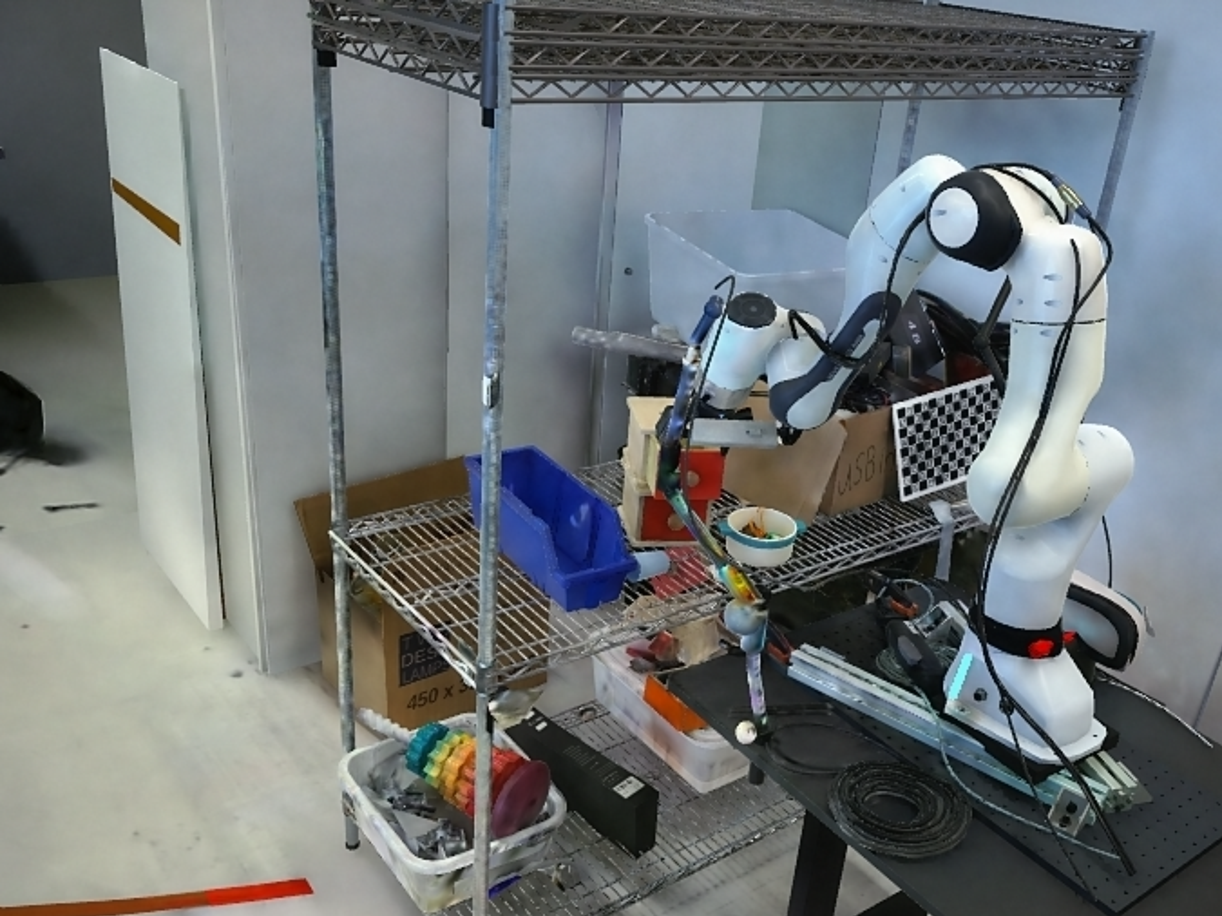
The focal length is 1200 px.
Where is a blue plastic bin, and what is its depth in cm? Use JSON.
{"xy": [569, 525], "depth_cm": 207.2}
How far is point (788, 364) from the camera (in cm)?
169.9
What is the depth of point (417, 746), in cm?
215.9
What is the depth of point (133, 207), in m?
2.876
